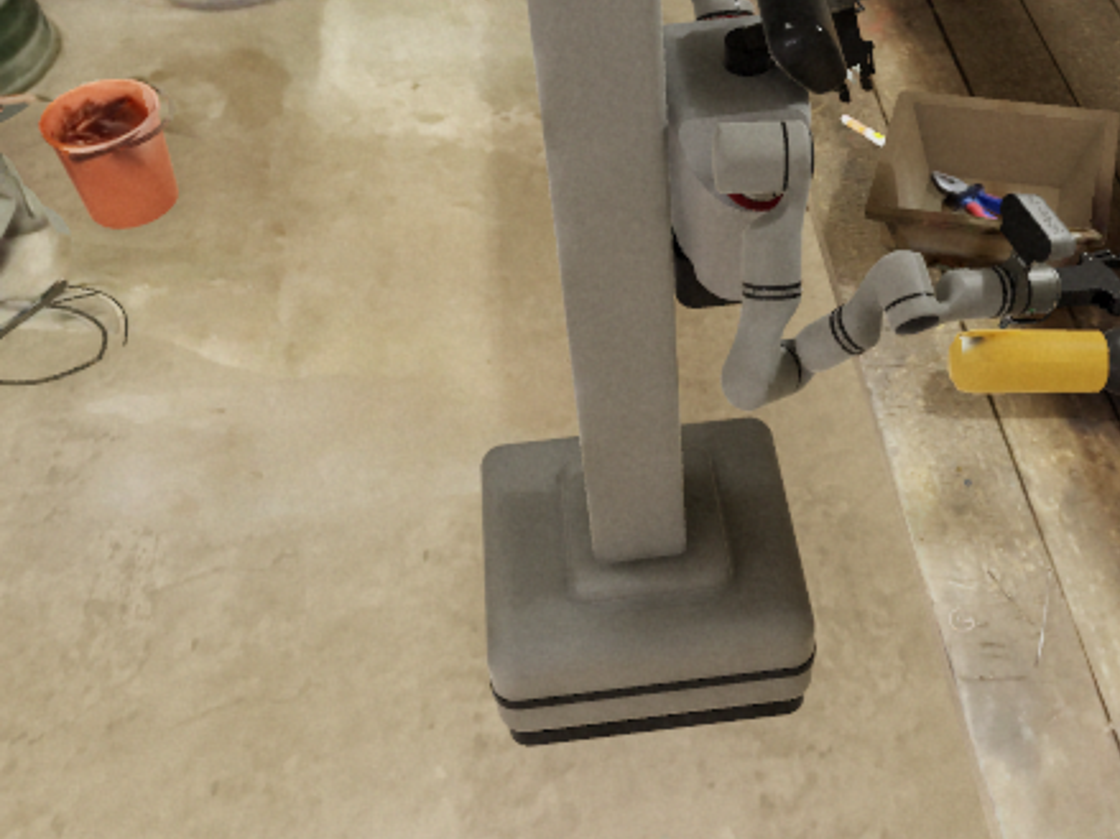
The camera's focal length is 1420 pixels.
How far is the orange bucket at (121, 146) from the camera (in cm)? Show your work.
True size ~ 37.7 cm
Edge pixels: (86, 83), (165, 214)
Size in the image = sqrt((165 - 86)**2 + (214 - 83)**2) = 153 px
Depth = focal length * true size / size in the image = 1420 * 37.7 / 153 = 349.9 cm
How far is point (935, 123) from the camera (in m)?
2.177
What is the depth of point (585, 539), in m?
2.406
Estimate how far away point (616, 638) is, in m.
2.314
